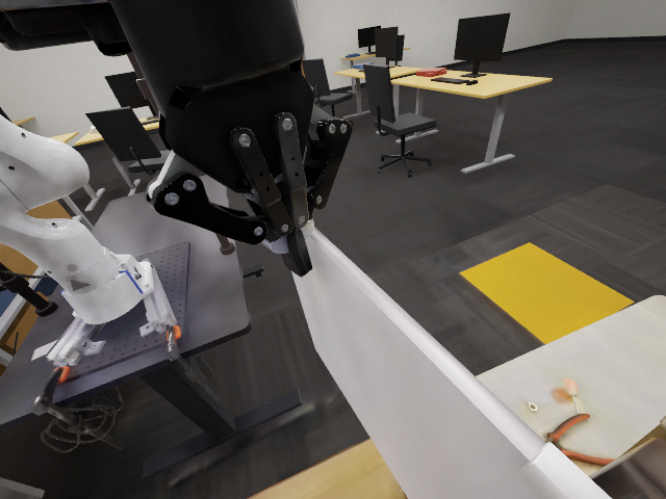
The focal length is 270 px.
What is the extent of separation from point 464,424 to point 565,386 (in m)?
0.651

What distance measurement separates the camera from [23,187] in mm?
494

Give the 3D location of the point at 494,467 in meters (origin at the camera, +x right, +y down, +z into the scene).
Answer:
(0.064, 0.087, 0.109)

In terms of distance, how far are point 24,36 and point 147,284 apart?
71.3 centimetres

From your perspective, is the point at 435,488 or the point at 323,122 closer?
the point at 323,122

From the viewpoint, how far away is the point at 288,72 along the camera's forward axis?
0.465 feet

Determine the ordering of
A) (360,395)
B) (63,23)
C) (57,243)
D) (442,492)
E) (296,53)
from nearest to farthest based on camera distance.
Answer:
1. (296,53)
2. (63,23)
3. (442,492)
4. (360,395)
5. (57,243)

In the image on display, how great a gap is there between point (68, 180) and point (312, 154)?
621mm

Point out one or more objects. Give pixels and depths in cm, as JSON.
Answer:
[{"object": "side cutters", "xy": [559, 430], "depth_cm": 51.2}]

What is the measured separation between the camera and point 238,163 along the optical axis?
142 mm

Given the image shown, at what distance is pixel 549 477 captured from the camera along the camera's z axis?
0.276ft

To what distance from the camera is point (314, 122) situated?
170 millimetres

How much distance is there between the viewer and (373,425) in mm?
288

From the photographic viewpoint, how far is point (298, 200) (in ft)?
0.549

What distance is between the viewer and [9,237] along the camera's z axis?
0.506 metres

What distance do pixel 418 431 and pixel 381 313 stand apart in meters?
0.088

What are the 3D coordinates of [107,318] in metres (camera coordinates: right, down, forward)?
(-0.541, 0.166, 0.659)

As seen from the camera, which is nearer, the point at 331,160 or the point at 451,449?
the point at 451,449
